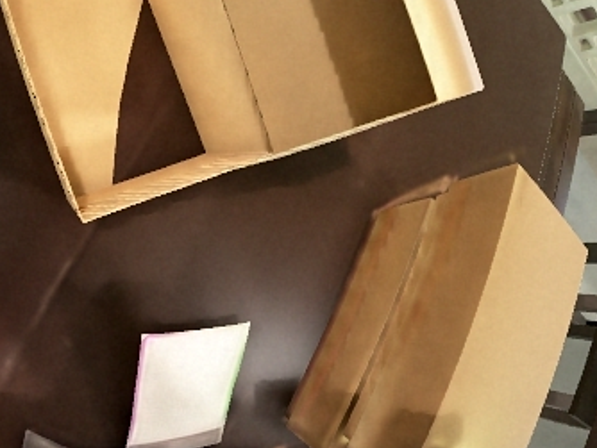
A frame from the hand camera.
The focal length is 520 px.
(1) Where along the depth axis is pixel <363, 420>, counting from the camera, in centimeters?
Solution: I'd estimate 20.6 cm.
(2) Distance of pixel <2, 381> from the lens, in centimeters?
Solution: The camera is 18.3 cm from pixel <2, 381>.
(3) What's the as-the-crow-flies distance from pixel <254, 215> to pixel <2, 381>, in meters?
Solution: About 0.137 m, straight-line.
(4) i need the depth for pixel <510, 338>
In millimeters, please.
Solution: 200 mm.
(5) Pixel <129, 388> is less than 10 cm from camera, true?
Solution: no
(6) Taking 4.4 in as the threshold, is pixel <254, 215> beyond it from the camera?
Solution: yes
